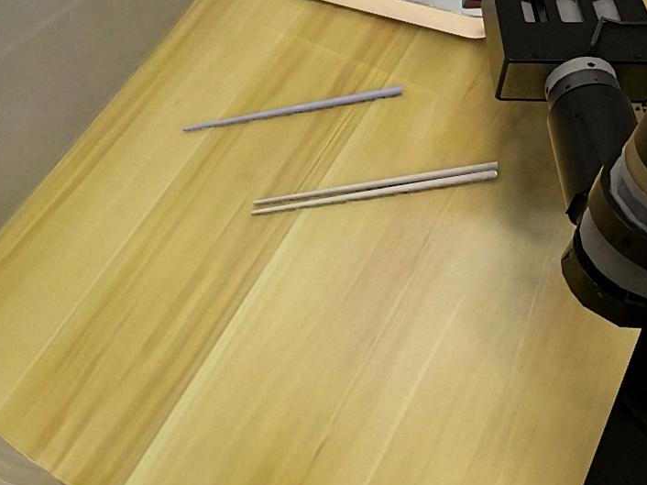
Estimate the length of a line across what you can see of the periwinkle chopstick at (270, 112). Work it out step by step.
True size ≈ 24.9 cm
Opposite edges: (182, 129), (402, 89)
Apparent size = √((402 - 182)² + (129 - 89)²) = 224 px
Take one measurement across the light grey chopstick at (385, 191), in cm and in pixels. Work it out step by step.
True size ≈ 25.0 cm
Opposite edges: (250, 213), (496, 173)
Apparent size = √((496 - 250)² + (213 - 173)²) = 249 px
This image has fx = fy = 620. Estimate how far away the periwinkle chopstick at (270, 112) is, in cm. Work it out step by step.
Depth = focal length × true size / apparent size = 620 × 24.9 / 224 = 68.9 cm
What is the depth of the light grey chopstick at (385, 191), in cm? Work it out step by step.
Depth = focal length × true size / apparent size = 620 × 25.0 / 249 = 62.2 cm
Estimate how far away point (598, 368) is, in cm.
52.2
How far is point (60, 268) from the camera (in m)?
0.64
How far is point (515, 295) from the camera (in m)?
0.56
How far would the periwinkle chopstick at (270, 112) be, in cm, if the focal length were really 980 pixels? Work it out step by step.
Depth = focal length × true size / apparent size = 980 × 24.9 / 224 = 108.9 cm
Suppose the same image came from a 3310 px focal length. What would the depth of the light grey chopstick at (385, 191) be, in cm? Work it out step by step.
Depth = focal length × true size / apparent size = 3310 × 25.0 / 249 = 332.3 cm
